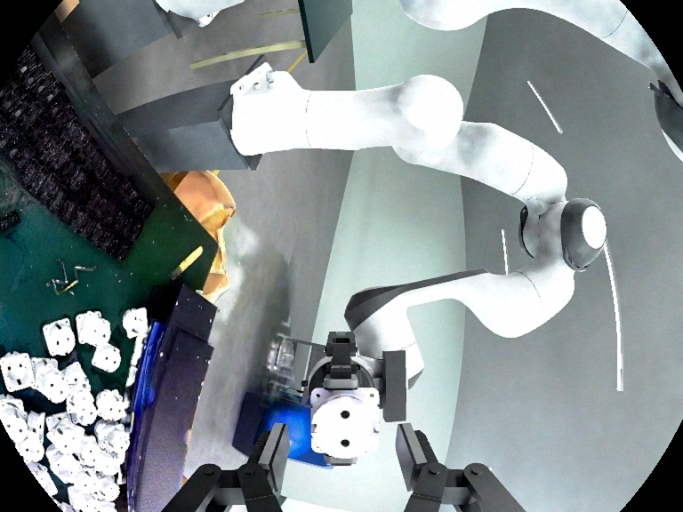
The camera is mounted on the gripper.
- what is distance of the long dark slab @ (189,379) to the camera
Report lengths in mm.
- ~408 millimetres
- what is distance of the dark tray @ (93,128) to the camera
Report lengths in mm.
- ~208 millimetres
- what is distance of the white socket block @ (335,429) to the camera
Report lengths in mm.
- ~131 millimetres
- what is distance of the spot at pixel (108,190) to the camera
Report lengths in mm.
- ~260 millimetres
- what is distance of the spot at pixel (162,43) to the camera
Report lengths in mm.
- ~781 millimetres
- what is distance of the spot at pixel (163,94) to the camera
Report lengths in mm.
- ~941 millimetres
